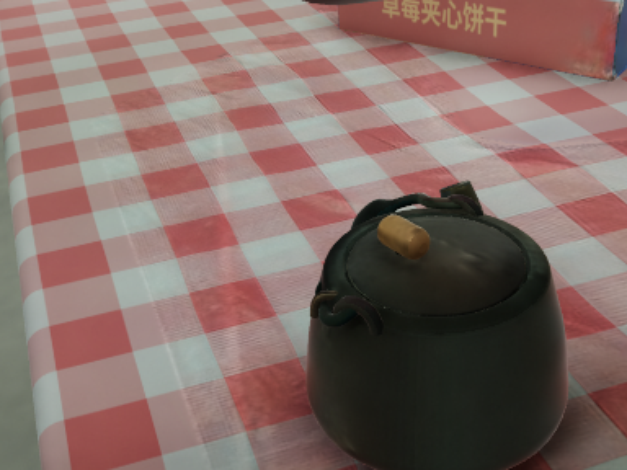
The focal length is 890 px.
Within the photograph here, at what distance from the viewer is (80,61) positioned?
65.2 centimetres

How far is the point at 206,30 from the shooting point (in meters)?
0.691

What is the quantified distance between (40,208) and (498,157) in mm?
245

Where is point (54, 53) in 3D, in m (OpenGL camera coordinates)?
(-0.194, 0.136, -0.670)

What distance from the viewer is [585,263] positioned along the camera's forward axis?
1.289 ft

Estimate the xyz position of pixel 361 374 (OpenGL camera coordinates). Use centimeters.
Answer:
(1.5, -4.4, -28.4)

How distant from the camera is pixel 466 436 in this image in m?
0.281

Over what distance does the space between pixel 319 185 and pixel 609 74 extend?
212 mm

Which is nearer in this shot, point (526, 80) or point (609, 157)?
point (609, 157)

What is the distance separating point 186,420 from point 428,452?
93 millimetres

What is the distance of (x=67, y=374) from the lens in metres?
0.352

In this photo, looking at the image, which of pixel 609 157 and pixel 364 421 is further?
pixel 609 157

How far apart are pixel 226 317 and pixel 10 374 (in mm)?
1215

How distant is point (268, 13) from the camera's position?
0.715 metres

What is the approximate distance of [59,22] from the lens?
2.406 feet

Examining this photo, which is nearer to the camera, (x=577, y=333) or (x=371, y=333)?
(x=371, y=333)

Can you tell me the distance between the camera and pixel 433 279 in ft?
0.936
